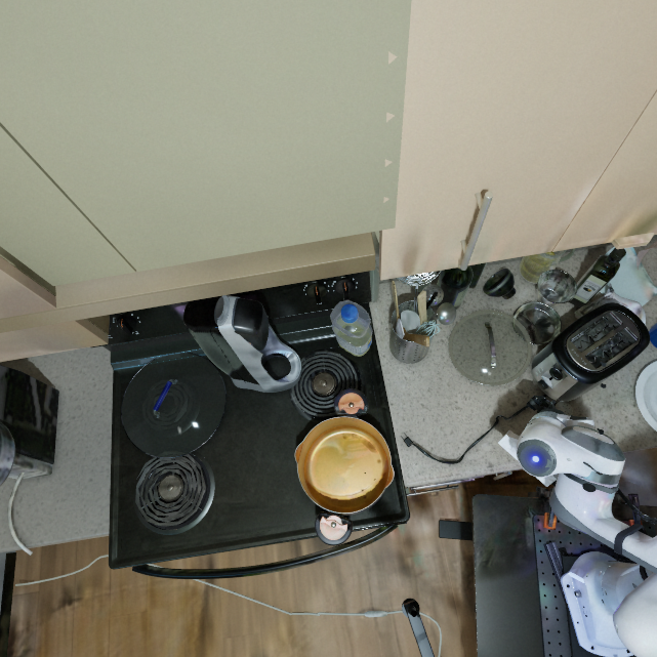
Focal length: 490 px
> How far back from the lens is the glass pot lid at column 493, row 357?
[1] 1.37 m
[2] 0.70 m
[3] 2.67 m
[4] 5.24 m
1
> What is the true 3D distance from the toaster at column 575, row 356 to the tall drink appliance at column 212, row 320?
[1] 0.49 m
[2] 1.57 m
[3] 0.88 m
3
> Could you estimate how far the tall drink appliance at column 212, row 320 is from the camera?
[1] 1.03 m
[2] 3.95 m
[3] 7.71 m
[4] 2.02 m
1
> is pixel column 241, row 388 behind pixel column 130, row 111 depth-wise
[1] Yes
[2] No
1
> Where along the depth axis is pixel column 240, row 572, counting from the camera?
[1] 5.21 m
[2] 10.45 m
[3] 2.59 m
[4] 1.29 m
4
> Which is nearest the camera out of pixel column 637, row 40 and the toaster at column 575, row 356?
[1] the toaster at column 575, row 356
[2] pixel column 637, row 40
2
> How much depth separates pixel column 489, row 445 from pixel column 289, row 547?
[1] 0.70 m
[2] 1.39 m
1
